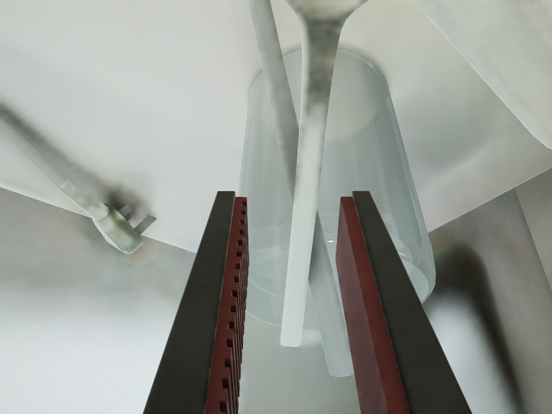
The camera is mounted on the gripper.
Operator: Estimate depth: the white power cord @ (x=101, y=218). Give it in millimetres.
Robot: Looks like 308 millimetres.
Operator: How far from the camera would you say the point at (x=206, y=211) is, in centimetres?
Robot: I'd estimate 33.1 centimetres.
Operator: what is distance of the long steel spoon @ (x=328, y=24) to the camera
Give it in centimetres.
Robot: Estimated at 8.6 centimetres.
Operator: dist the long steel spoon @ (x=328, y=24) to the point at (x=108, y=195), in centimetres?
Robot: 26.0 centimetres or so.
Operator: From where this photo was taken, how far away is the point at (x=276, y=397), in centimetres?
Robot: It's about 36.6 centimetres away.
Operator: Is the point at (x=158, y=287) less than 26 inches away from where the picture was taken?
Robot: yes
